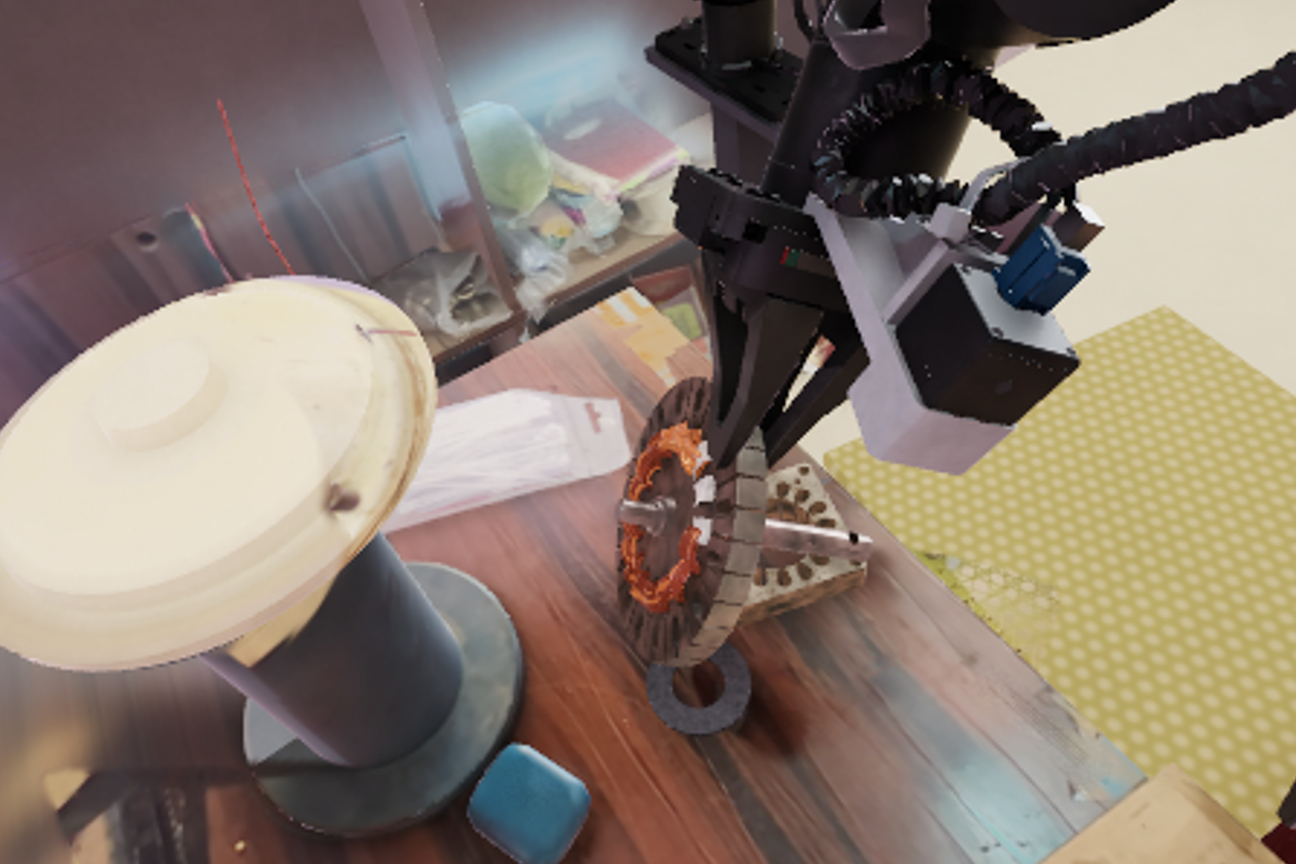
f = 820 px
[request] Width of the blue earbud case please. Answer in cm. Number only.
[reply] 5.0
[request] Could you figure out which of the dark grey round armature @ (691, 526) and the cream round disc is farther away?
[reply] dark grey round armature
